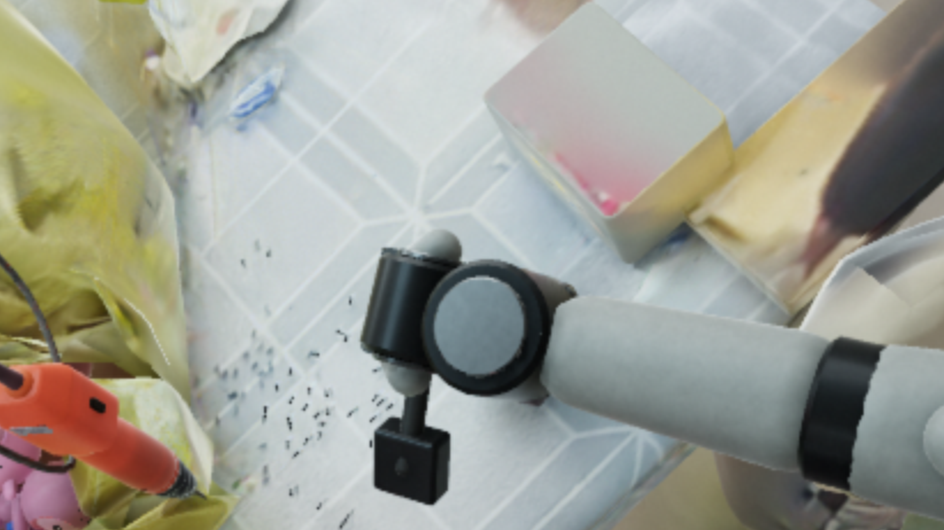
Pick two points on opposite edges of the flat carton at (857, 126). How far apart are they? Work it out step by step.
True span ≈ 11.1 cm
Edges: (814, 78), (923, 199)
Span in pixels = √((923 − 814)² + (199 − 78)²) = 163 px
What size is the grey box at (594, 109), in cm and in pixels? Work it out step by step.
True span ≈ 15.0 cm
Edges: (533, 48), (686, 201)
Span in pixels = √((686 − 533)² + (201 − 48)²) = 216 px
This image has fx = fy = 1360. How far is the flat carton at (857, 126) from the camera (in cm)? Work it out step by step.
Distance = focal length × true span / span in pixels = 1360 × 11.1 / 163 = 92.6 cm
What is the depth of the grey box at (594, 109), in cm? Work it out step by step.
Distance = focal length × true span / span in pixels = 1360 × 15.0 / 216 = 94.4 cm
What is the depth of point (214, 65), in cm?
110.6
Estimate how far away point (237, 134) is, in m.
1.091
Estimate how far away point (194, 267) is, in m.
1.060
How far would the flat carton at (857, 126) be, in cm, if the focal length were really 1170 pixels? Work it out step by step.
Distance = focal length × true span / span in pixels = 1170 × 11.1 / 163 = 79.7 cm
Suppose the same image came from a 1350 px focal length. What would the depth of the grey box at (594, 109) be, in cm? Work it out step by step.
Distance = focal length × true span / span in pixels = 1350 × 15.0 / 216 = 93.8 cm
